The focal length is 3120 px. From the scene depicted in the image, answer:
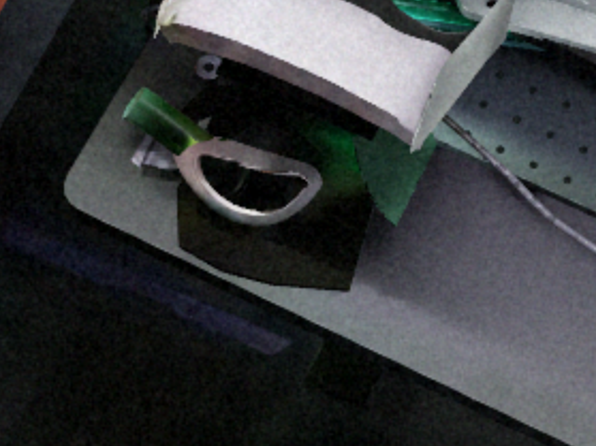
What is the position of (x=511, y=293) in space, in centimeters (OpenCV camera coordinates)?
(14.3, 4.7, 208.8)

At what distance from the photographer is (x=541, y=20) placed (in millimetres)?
2106

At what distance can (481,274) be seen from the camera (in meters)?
2.095

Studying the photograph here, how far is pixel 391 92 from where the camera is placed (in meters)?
1.912

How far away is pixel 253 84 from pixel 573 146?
0.812 ft

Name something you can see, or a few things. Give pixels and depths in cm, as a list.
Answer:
- white curved band (327,48): 191.4 cm

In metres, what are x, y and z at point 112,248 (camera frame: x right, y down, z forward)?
(-0.180, 0.025, 3.036)

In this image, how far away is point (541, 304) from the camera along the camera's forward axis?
2084 mm

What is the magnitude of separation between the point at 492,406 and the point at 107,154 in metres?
0.319

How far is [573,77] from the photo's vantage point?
2138 mm

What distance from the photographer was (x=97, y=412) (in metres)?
2.967

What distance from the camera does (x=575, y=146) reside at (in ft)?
6.946

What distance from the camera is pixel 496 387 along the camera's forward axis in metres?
2.061
